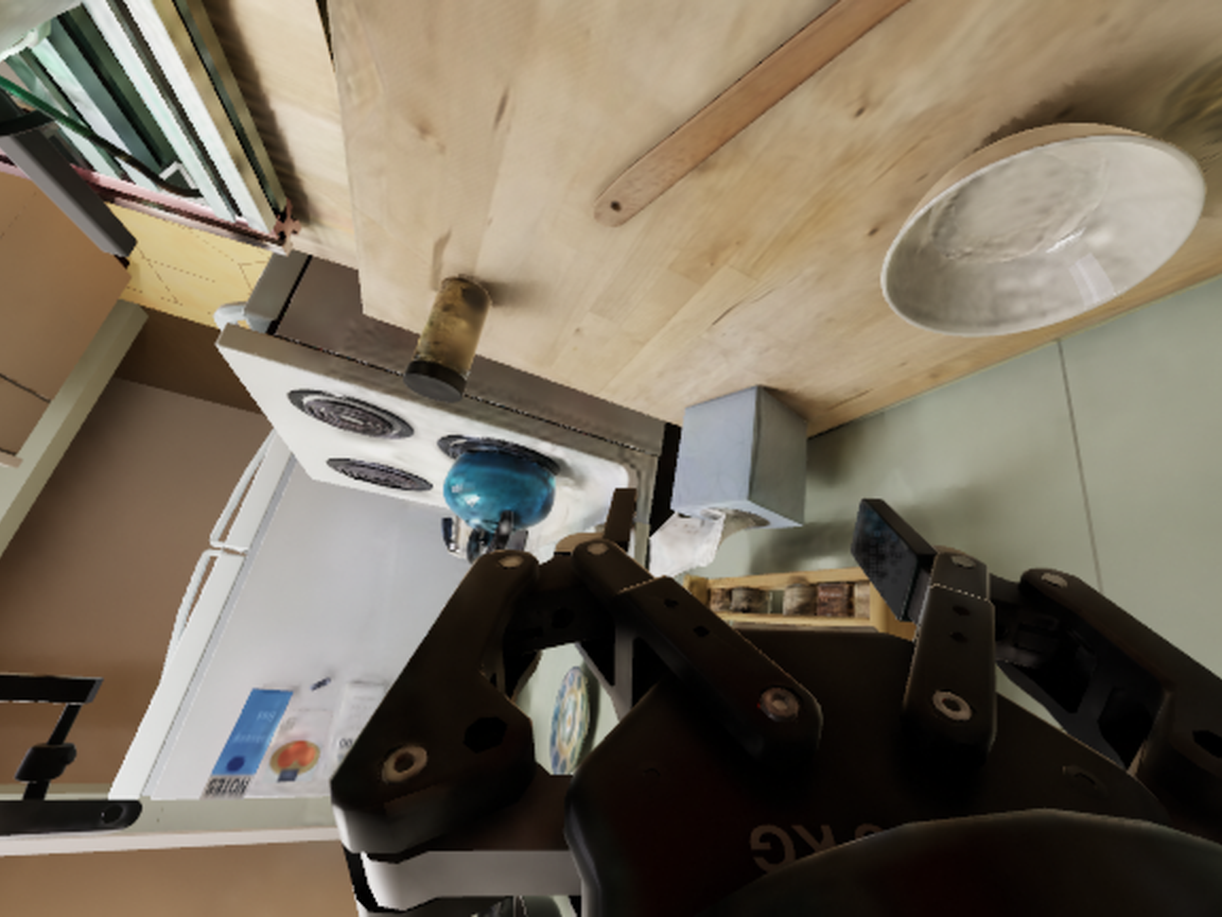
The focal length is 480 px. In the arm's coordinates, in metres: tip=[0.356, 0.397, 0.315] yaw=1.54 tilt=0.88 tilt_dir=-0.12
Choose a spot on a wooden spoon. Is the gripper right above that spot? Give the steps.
Wooden spoon: at (805, 58)
Going straight down, the gripper lands at: (776, 89)
Gap right in the image ~ 0.011 m
Gap up in the image ~ 0.016 m
Image right, in the arm's axes = (cos(yaw), sin(yaw)) = (cos(1.54), sin(1.54)) = (0.031, 1.000)
Image up, in the arm's axes = (-sin(yaw), cos(yaw)) = (-1.000, 0.031)
Move = gap right * image right + gap up * image up = 0.011 * (0.031, 1.000) + 0.016 * (-1.000, 0.031) = (-0.016, 0.011) m
Target = tip + move = (0.356, 0.397) + (-0.016, 0.011) = (0.340, 0.408) m
Length of the move = sqrt((-0.016)**2 + 0.011**2) = 0.019 m
Lined up (within 0.02 m)? 0.019 < 0.02, so yes
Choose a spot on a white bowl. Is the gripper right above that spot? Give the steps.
White bowl: at (1038, 234)
Going straight down, the gripper lands at: (776, 89)
Gap right in the image ~ 0.183 m
Gap up in the image ~ -0.056 m
Image right, in the arm's axes = (cos(yaw), sin(yaw)) = (cos(1.54), sin(1.54)) = (0.031, 1.000)
Image up, in the arm's axes = (-sin(yaw), cos(yaw)) = (-1.000, 0.031)
Move = gap right * image right + gap up * image up = 0.183 * (0.031, 1.000) + (-0.056) * (-1.000, 0.031) = (0.062, 0.181) m
Target = tip + move = (0.356, 0.397) + (0.062, 0.181) = (0.418, 0.578) m
Length of the move = sqrt(0.062**2 + 0.181**2) = 0.191 m
Lined up (within 0.02 m)? 0.191 >= 0.02, so no
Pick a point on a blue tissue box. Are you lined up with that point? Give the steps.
Blue tissue box: at (743, 463)
Going straight down, the gripper lands at: (776, 89)
Gap right in the image ~ 0.051 m (measured parallel to the ground, though from here the point appears left of the landing spot)
Gap up in the image ~ -0.310 m
Image right, in the arm's axes = (cos(yaw), sin(yaw)) = (cos(1.54), sin(1.54)) = (0.031, 1.000)
Image up, in the arm's axes = (-sin(yaw), cos(yaw)) = (-1.000, 0.031)
Move = gap right * image right + gap up * image up = 0.051 * (0.031, 1.000) + (-0.310) * (-1.000, 0.031) = (0.312, 0.041) m
Target = tip + move = (0.356, 0.397) + (0.312, 0.041) = (0.668, 0.438) m
Length of the move = sqrt(0.312**2 + 0.041**2) = 0.315 m
Lined up (within 0.02 m)? 0.315 >= 0.02, so no
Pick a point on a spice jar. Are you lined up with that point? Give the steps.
Spice jar: at (455, 321)
Going straight down, the gripper lands at: (776, 89)
Gap right in the image ~ -0.224 m
Gap up in the image ~ -0.194 m
Image right, in the arm's axes = (cos(yaw), sin(yaw)) = (cos(1.54), sin(1.54)) = (0.031, 1.000)
Image up, in the arm's axes = (-sin(yaw), cos(yaw)) = (-1.000, 0.031)
Move = gap right * image right + gap up * image up = -0.224 * (0.031, 1.000) + (-0.194) * (-1.000, 0.031) = (0.187, -0.230) m
Target = tip + move = (0.356, 0.397) + (0.187, -0.230) = (0.543, 0.167) m
Length of the move = sqrt(0.187**2 + (-0.230)**2) = 0.296 m
Lined up (within 0.02 m)? 0.296 >= 0.02, so no
